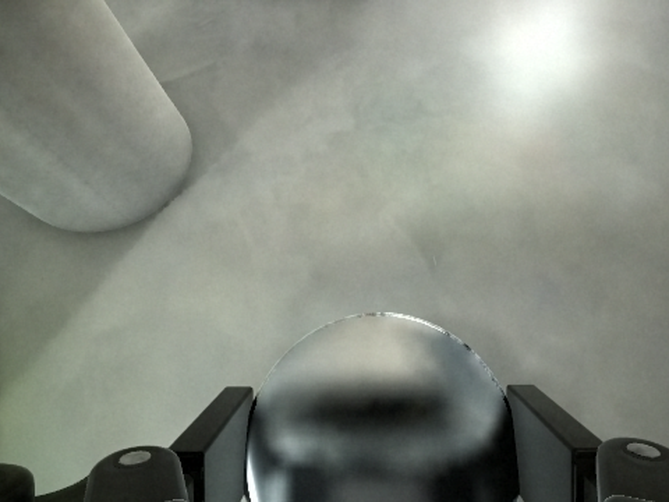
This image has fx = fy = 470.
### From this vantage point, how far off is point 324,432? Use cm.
~10.7 centimeters

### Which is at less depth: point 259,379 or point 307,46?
Point 259,379

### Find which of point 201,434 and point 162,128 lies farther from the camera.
Point 162,128

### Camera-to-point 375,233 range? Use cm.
~20.2 centimeters

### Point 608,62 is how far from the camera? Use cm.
~22.7 centimeters

